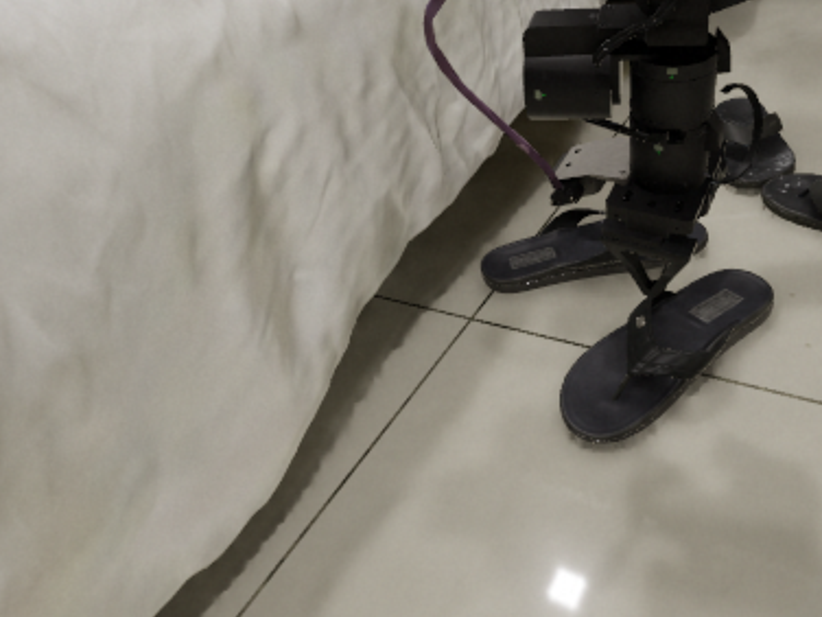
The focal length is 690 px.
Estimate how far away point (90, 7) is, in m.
0.463
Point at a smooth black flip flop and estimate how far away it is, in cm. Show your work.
Pixel: (713, 305)
Endpoints: (629, 313), (692, 382)
Size in the image = sqrt((692 - 629)**2 + (382 - 313)**2) = 93 px
True size ~ 9.2 cm
Distance = focal length * true size / size in the image = 690 * 9.2 / 93 = 68.3 cm
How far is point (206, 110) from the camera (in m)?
0.504
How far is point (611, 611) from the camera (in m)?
0.508
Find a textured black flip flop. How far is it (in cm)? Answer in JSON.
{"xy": [818, 198], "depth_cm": 82.1}
